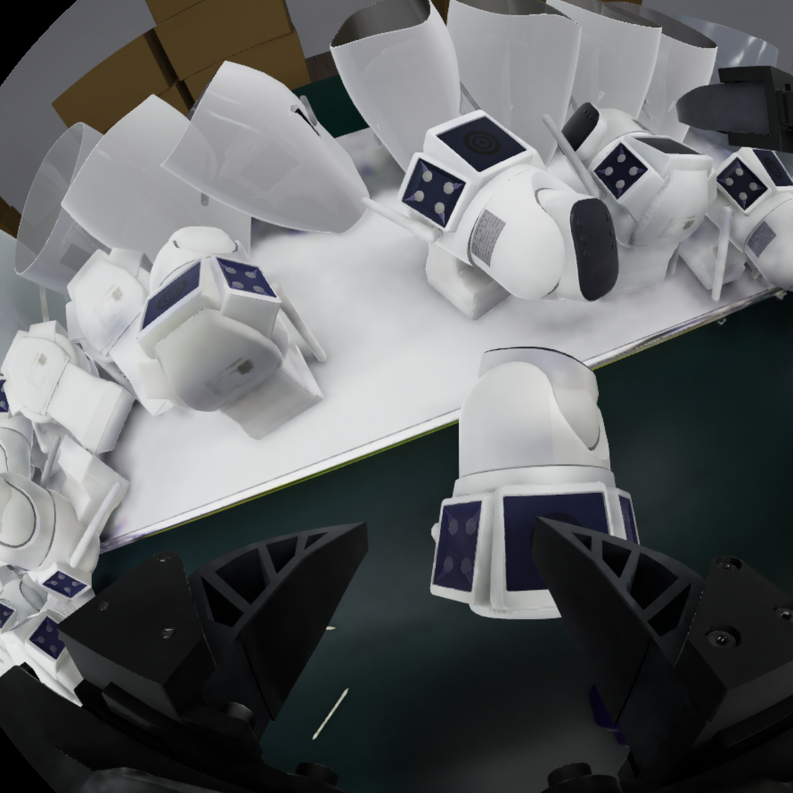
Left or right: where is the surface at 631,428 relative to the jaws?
Right, that's it.

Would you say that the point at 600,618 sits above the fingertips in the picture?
No.

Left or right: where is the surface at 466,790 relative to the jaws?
Right, that's it.

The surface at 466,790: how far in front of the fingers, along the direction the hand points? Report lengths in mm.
I'd say 62 millimetres.

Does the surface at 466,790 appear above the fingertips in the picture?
No.

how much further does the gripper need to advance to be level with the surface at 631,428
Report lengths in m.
0.215 metres from the fingertips.

